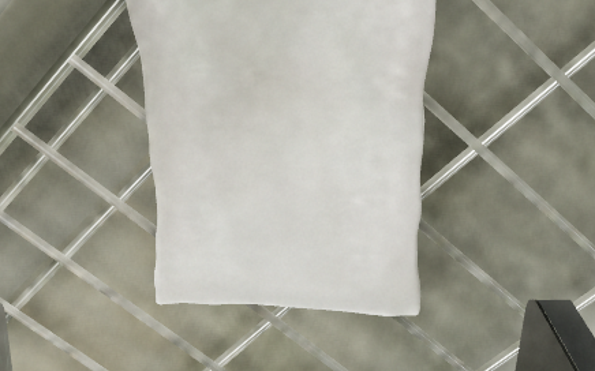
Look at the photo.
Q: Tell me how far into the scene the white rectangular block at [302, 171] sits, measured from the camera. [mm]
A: 213
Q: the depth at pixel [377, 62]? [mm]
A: 198
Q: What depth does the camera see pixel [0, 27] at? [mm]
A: 214
